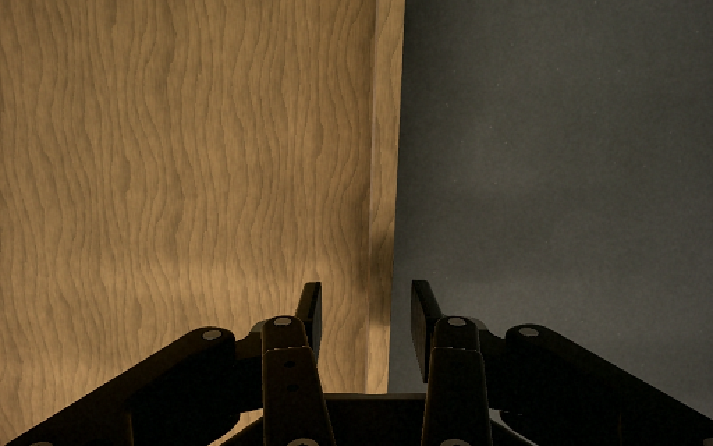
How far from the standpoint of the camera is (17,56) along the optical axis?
179 millimetres

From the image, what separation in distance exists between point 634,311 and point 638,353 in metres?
0.02

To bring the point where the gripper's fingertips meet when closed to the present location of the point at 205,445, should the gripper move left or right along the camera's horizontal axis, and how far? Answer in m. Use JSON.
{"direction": "left", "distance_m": 0.043}

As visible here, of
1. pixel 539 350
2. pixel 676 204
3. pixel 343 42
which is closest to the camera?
pixel 539 350

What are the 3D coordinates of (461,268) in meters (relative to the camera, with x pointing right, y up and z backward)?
(0.047, -0.020, -0.205)

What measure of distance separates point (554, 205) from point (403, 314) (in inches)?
3.24

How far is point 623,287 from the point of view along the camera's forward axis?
0.21 metres

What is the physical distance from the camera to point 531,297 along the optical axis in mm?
209

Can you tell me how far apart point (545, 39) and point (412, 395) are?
14.9cm

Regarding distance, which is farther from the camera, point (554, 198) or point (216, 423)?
point (554, 198)

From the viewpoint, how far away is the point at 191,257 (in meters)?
0.20

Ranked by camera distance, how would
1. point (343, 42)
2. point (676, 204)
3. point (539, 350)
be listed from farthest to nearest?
point (676, 204) > point (343, 42) > point (539, 350)

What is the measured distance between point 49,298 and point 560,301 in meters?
0.23

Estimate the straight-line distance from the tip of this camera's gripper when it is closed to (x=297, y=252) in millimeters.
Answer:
42

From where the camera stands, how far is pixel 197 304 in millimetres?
206

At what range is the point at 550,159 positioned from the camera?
0.19 meters

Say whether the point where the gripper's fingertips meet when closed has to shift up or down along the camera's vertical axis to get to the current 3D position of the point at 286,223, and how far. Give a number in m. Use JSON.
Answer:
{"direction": "up", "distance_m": 0.031}

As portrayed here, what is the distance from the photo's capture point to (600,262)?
0.670 ft

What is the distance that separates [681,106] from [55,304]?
0.28m

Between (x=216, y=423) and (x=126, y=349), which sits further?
(x=126, y=349)

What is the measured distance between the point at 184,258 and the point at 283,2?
0.372ft

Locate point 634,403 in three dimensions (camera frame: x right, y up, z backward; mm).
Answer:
(56, -37, -93)

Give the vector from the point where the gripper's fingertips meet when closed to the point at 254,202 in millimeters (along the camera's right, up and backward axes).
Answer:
(-47, 40, -17)

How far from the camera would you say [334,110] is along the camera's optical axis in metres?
0.18

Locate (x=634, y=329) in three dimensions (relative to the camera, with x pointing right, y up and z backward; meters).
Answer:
(0.129, -0.049, -0.212)

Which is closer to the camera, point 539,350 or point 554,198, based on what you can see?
point 539,350

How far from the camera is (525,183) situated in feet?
0.64
